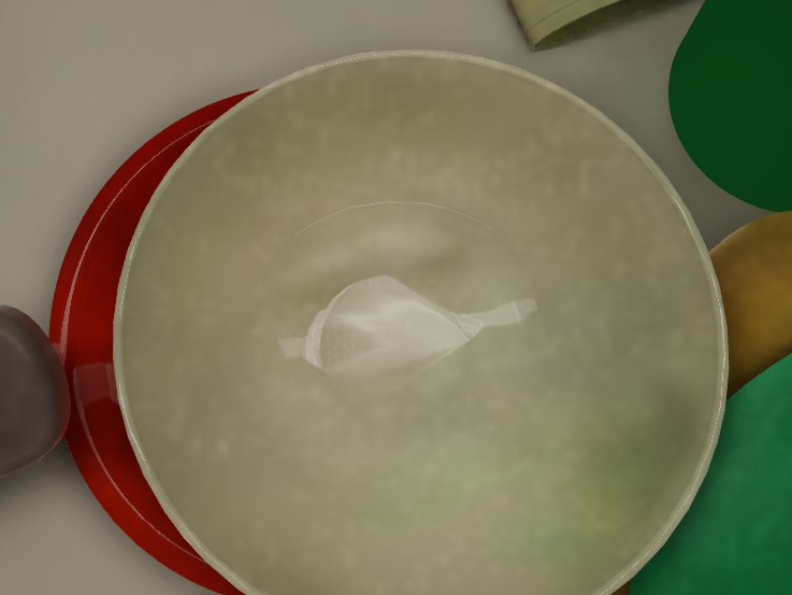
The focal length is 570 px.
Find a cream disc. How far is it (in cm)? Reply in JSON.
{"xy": [337, 278], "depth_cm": 11.2}
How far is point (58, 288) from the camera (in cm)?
11.0
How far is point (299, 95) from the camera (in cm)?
8.9
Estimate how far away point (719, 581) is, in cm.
7.5
